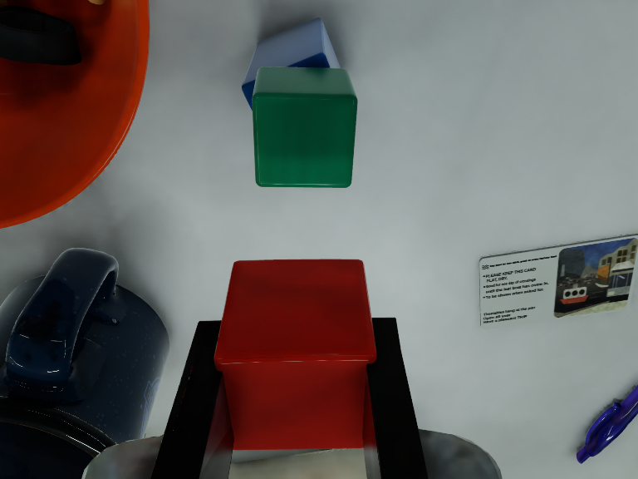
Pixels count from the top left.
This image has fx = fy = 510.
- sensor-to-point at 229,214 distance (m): 0.263
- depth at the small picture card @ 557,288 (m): 0.289
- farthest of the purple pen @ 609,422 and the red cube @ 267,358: purple pen
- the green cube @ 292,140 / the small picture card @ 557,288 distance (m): 0.212
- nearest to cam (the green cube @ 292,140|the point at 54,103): green cube @ 292,140
